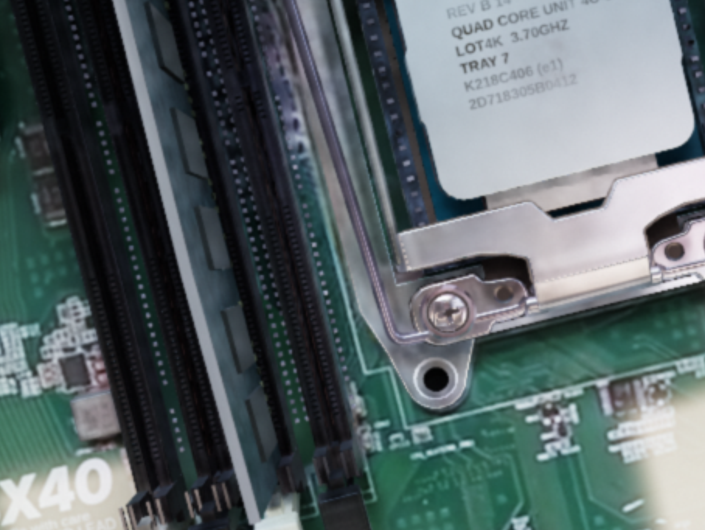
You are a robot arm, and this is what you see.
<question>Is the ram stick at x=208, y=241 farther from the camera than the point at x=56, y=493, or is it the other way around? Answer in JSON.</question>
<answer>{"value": "point at x=56, y=493"}</answer>
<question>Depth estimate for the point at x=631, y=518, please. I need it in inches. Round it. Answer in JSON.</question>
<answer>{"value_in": 5}</answer>
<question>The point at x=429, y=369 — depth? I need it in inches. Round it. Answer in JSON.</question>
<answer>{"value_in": 5}</answer>
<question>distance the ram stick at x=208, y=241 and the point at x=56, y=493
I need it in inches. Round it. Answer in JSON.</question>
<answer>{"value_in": 2}</answer>
